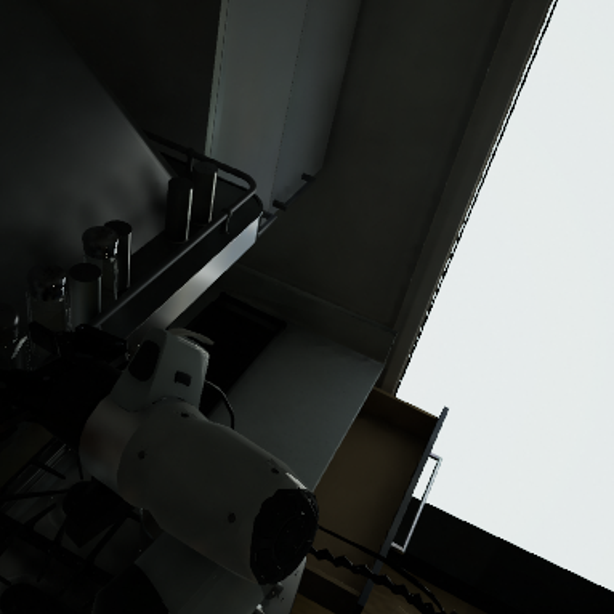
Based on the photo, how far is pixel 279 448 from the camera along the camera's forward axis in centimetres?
171.0

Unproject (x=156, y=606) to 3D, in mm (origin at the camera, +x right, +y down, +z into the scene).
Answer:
(-107, 213, 491)

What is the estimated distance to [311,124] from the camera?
156.2 centimetres

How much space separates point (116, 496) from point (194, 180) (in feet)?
1.531

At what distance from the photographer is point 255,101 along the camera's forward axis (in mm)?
1227

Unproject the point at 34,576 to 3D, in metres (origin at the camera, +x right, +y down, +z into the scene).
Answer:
(-0.545, 0.539, 1.382)

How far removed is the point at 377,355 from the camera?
2.004 m

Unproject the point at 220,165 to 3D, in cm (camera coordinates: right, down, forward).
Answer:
(-12.5, -20.3, 102.6)

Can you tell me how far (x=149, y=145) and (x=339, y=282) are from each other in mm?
1101

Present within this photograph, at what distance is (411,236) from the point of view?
179.2 centimetres

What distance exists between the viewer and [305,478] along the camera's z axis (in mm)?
1656

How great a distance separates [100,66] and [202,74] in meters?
0.191

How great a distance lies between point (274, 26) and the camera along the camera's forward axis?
1.173 m

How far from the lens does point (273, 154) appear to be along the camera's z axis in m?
1.416

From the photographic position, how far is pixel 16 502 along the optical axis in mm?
1493
